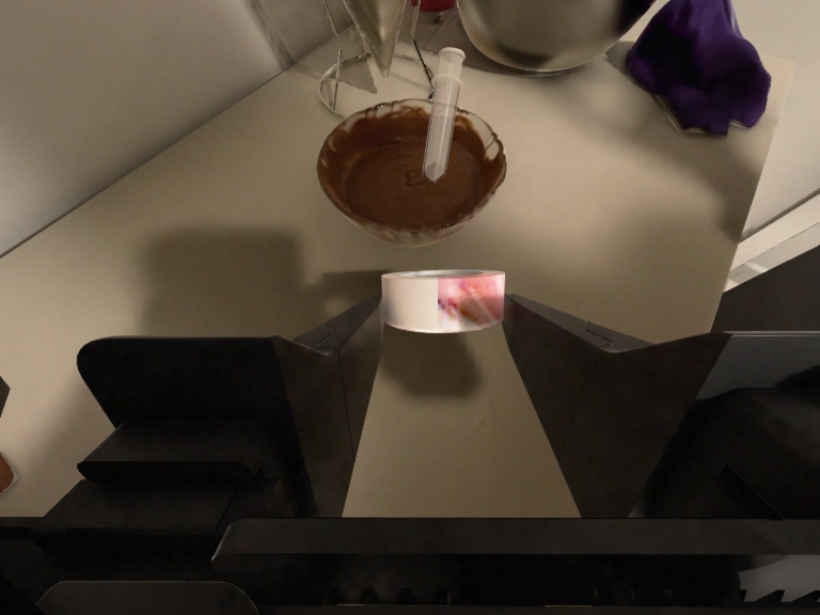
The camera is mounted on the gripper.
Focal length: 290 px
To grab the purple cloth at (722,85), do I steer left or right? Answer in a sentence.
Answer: I'd say right.
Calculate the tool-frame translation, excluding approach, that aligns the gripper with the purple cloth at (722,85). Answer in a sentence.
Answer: The sideways and vertical offset from the gripper's axis to the purple cloth at (722,85) is 26.1 centimeters to the right and 10.9 centimeters up.
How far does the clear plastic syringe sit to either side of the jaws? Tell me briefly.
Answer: Just about 0.9 centimeters to the right.
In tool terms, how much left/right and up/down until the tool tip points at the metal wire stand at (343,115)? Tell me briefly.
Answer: 7.8 centimeters to the left and 9.0 centimeters up, roughly.
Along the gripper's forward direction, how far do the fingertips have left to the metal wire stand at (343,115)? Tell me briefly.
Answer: Around 23.5 centimeters to go.
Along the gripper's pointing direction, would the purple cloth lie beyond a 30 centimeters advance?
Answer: no
